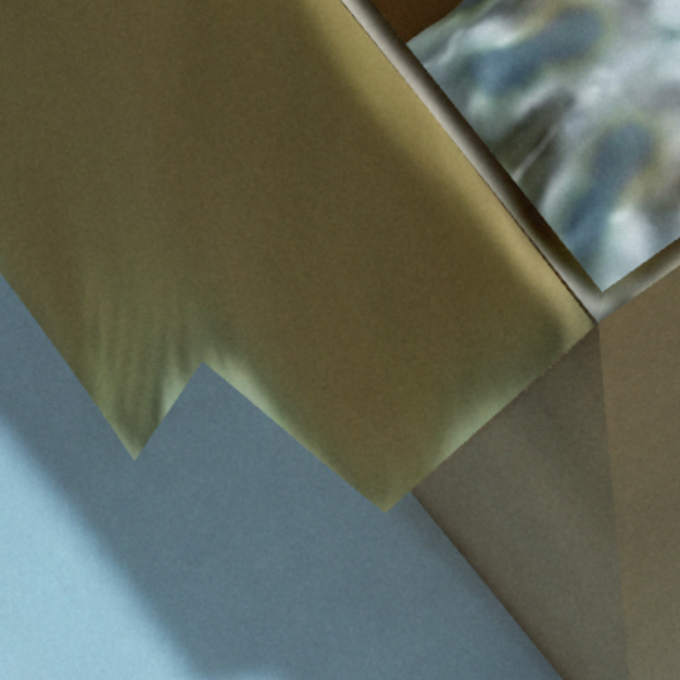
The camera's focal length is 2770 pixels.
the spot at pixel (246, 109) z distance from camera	74.5 cm
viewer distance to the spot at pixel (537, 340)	67.8 cm
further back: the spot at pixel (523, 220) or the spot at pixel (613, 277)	The spot at pixel (613, 277)
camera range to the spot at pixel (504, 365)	69.3 cm
